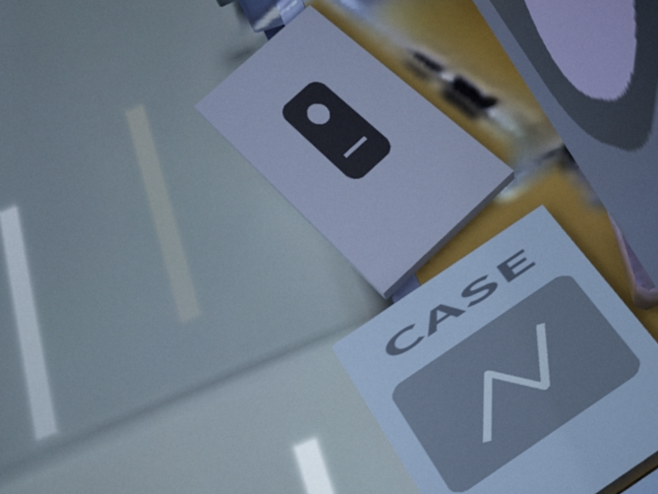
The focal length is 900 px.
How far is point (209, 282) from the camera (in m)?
0.594
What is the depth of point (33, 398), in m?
0.590
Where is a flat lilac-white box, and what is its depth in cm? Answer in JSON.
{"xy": [302, 129], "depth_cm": 54.2}
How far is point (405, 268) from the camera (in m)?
0.489
